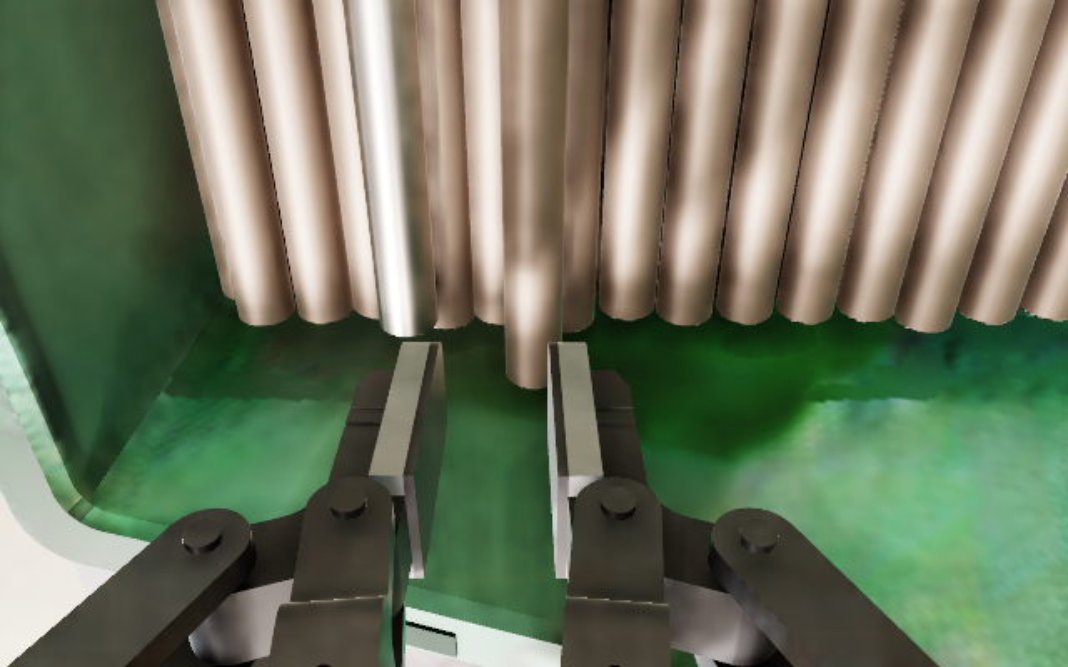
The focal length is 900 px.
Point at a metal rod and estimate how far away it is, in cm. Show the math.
Location: (524, 94)
Endpoints: (502, 194), (565, 194)
Apparent span = 565 − 502 = 63 px
True span ≈ 1.2 cm
Depth = focal length × true span ÷ apparent span = 900 × 1.2 ÷ 63 = 17.1 cm
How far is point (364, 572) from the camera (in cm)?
11.5
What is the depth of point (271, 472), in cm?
18.8
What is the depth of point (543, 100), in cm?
16.1
